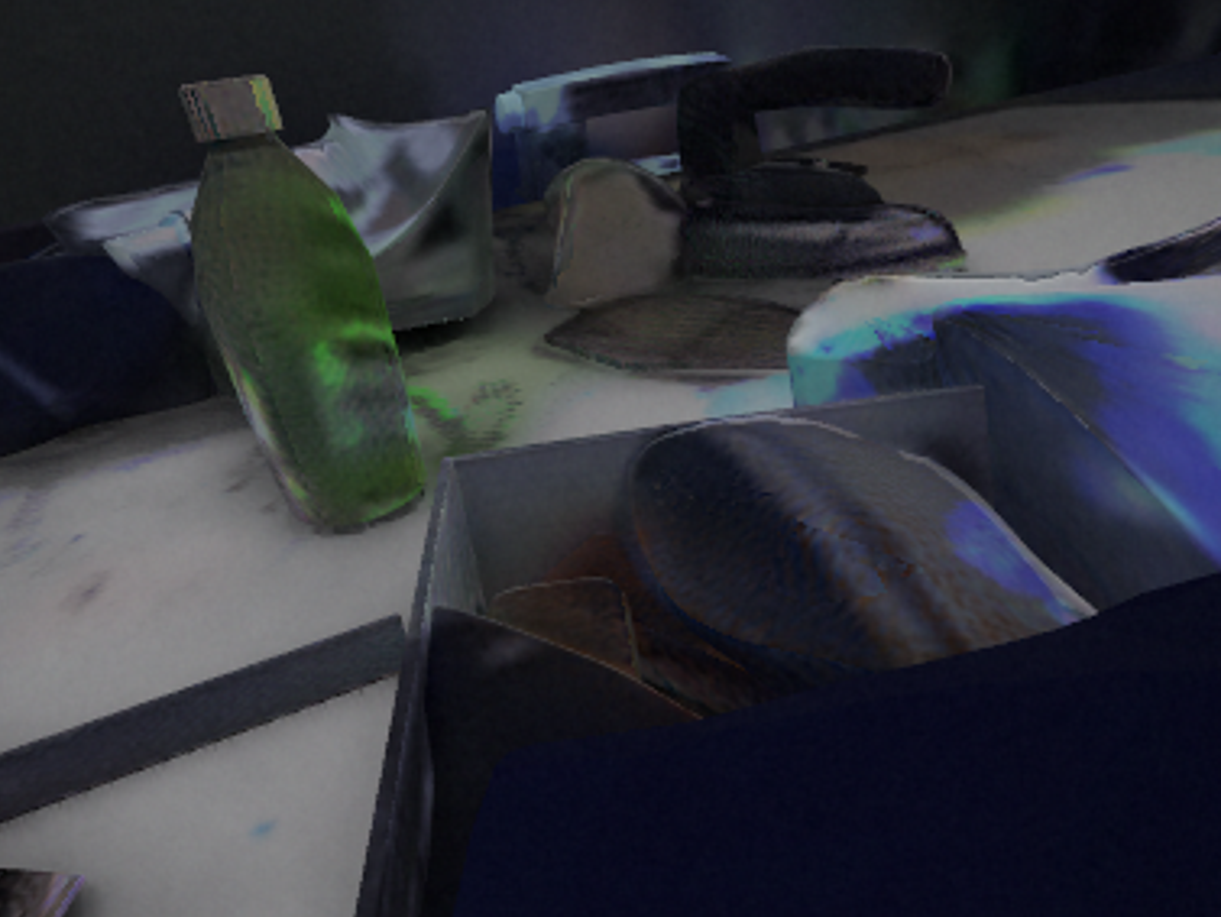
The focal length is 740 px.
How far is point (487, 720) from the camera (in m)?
0.135
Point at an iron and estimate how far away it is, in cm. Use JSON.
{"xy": [727, 228], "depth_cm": 57.1}
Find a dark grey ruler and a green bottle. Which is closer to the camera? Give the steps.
Dark grey ruler: at (108, 750), depth: about 23.5 cm
Green bottle: at (293, 309), depth: about 27.9 cm
Comparison: 23.5 < 27.9
Answer: dark grey ruler
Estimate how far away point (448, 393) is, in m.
0.460
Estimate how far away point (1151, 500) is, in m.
0.149
